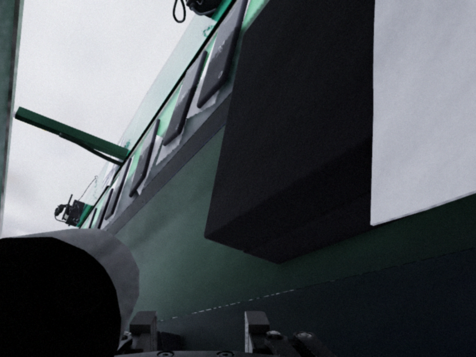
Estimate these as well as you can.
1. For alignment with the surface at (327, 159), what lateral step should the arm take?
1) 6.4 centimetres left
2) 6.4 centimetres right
2
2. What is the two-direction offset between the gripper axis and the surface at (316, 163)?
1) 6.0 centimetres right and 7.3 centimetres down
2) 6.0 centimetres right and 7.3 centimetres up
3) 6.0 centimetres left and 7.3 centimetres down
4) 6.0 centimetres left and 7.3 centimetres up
2
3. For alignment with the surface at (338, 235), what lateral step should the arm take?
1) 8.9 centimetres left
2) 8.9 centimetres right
2
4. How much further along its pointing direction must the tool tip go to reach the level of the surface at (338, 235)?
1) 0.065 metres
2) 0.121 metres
2
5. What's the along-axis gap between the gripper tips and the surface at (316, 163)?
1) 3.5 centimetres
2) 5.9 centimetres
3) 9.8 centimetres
2
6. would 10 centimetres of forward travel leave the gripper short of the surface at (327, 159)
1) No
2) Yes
1
